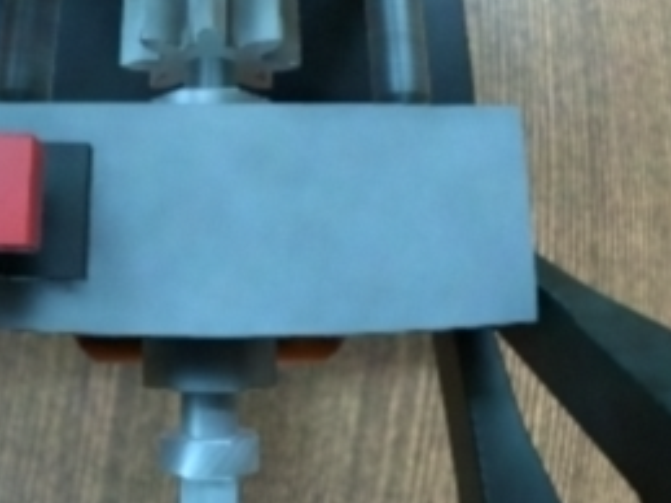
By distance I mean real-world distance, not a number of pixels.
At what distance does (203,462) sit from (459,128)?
0.048 metres

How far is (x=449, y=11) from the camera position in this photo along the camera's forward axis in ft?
0.564

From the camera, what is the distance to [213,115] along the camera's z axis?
0.220 feet

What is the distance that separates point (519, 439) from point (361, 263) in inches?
1.64

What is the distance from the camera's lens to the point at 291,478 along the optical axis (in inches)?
6.85

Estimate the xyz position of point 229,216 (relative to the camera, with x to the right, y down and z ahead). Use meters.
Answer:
(-0.011, -0.003, 0.066)

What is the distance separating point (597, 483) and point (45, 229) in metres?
0.184

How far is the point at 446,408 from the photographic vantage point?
3.93 inches

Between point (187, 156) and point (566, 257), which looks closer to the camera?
point (187, 156)

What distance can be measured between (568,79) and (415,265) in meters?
0.155

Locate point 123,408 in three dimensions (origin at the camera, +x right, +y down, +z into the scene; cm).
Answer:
(-5.4, 4.3, 16.8)

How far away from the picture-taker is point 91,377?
0.548ft

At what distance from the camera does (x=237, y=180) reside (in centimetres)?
6.7

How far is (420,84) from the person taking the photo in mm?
87

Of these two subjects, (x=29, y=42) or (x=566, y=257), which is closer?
(x=29, y=42)

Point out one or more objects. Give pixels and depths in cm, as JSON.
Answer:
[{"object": "block assembly", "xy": [66, 208], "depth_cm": 6.1}]

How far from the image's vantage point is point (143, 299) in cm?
6.4
